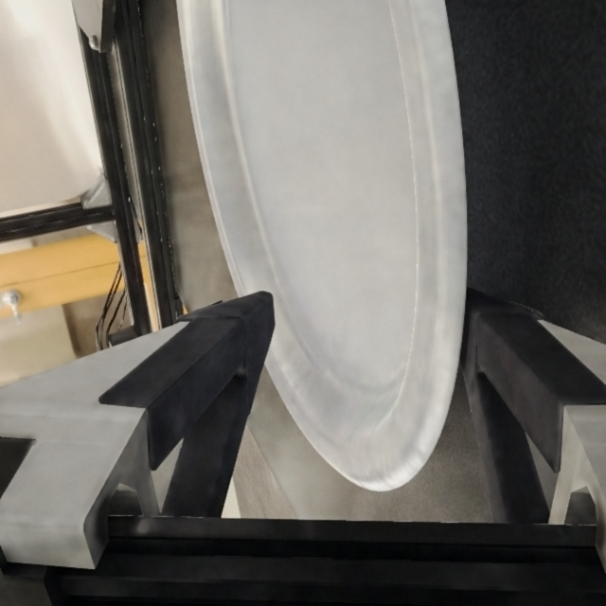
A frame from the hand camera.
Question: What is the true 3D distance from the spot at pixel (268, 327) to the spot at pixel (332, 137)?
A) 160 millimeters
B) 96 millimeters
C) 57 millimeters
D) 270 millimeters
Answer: B)

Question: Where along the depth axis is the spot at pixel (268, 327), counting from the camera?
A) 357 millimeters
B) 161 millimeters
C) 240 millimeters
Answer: B)

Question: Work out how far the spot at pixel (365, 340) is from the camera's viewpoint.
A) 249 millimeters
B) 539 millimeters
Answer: A)

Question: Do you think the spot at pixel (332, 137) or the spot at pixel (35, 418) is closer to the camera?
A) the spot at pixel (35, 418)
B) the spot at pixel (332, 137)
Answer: A)

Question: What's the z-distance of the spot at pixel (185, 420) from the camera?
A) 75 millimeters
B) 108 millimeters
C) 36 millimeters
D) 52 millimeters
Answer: B)

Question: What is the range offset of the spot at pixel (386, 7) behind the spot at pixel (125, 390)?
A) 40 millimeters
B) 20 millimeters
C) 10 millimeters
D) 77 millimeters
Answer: D)

